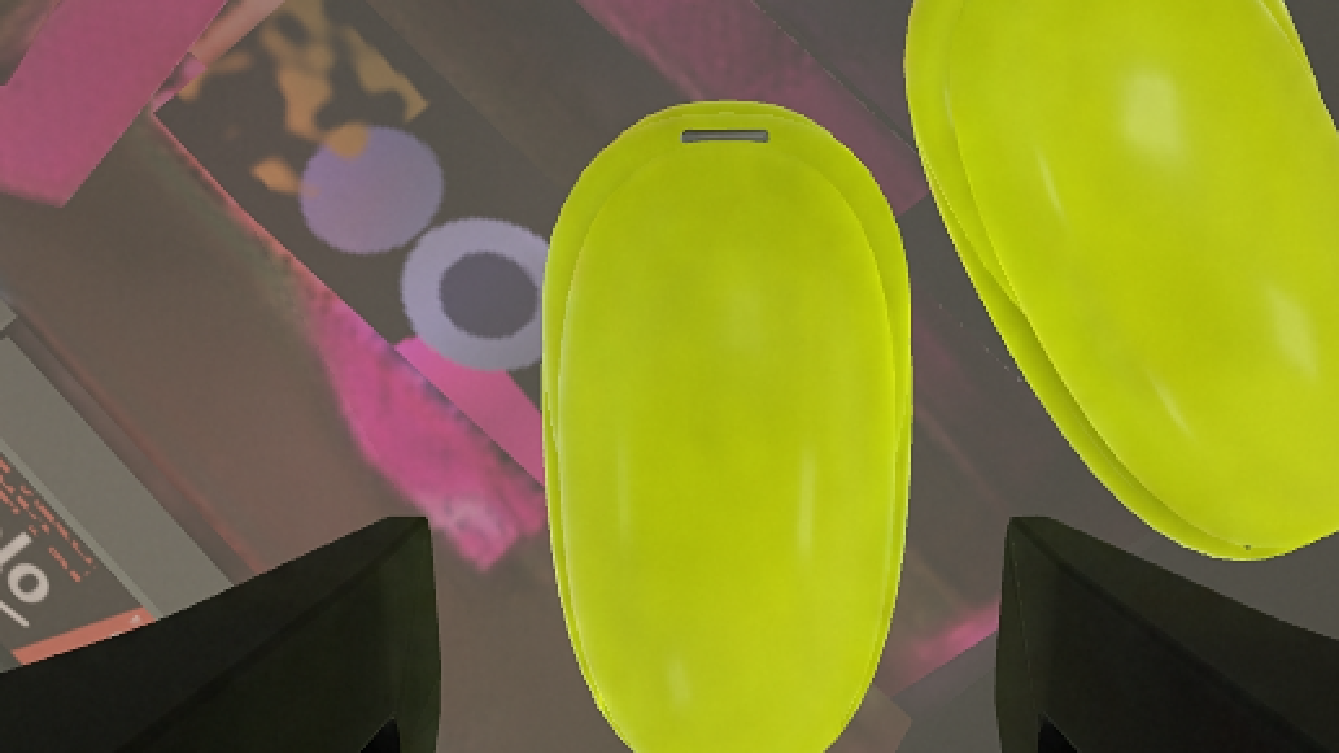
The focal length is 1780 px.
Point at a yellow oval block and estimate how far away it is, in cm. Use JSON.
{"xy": [696, 463], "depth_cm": 13.2}
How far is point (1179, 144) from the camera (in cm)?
12.7
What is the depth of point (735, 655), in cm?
13.5
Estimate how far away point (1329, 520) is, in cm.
13.6
